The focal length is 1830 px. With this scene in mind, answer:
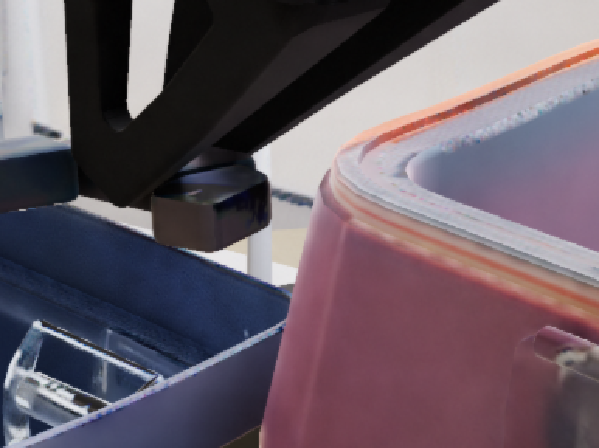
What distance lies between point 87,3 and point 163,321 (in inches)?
9.44

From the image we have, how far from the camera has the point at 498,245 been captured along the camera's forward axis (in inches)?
14.41

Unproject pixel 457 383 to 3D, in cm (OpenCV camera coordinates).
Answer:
(3.2, 3.3, 37.6)

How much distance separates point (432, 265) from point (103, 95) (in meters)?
0.098

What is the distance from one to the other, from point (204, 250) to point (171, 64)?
50 mm

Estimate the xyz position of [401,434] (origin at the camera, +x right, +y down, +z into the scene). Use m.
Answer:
(0.022, 0.045, 0.390)

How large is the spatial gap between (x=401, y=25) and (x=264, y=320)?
216 mm

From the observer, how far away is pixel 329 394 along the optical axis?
405 mm

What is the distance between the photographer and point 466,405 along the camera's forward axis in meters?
0.375

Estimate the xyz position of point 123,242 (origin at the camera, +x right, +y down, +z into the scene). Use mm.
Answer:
(-51, 5, 532)

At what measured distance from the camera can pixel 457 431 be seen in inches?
14.89

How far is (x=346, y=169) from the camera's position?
408 mm

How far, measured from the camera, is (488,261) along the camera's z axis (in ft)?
1.207

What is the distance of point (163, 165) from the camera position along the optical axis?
0.297 meters

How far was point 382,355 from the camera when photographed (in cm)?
39.0

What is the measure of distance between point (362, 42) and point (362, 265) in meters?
0.102

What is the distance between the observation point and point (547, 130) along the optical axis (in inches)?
18.47

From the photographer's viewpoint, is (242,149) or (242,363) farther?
(242,363)

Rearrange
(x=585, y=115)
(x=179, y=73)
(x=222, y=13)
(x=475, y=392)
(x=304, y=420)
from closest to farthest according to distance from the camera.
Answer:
(x=222, y=13) < (x=179, y=73) < (x=475, y=392) < (x=304, y=420) < (x=585, y=115)

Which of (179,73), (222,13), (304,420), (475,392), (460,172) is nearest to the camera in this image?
(222,13)

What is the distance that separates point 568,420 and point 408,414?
0.046 meters

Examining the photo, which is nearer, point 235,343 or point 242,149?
point 242,149

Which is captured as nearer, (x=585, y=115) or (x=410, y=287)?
(x=410, y=287)
